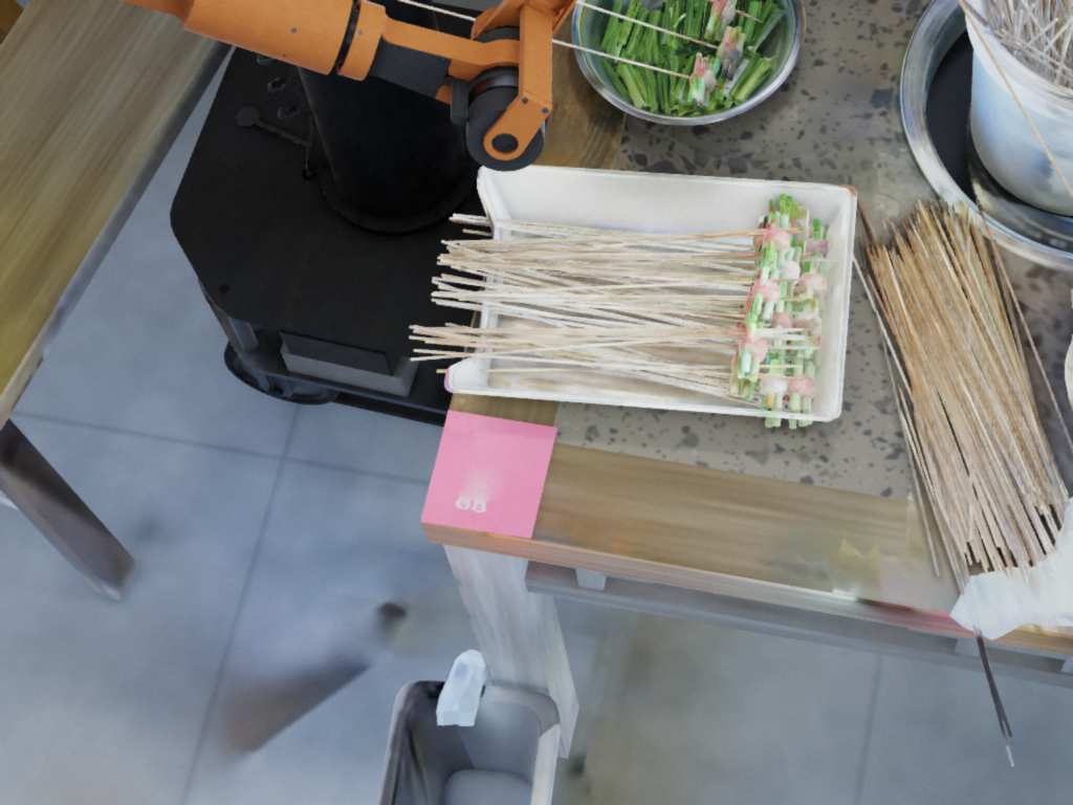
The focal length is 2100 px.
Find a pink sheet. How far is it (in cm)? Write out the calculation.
Pixel: (484, 478)
Edges: (435, 461), (542, 487)
Span in the image = √((542 - 435)² + (487 - 461)²) = 110 px
Actual span ≈ 10.1 cm
Distance = focal length · actual span / span in the image = 2100 · 10.1 / 110 = 192.8 cm
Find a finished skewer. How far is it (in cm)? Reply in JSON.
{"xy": [717, 25], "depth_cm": 205.4}
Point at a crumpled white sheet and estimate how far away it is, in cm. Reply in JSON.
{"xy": [1054, 602], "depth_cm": 178.2}
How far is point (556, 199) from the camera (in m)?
1.976
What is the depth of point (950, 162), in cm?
205.3
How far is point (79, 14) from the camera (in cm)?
258.7
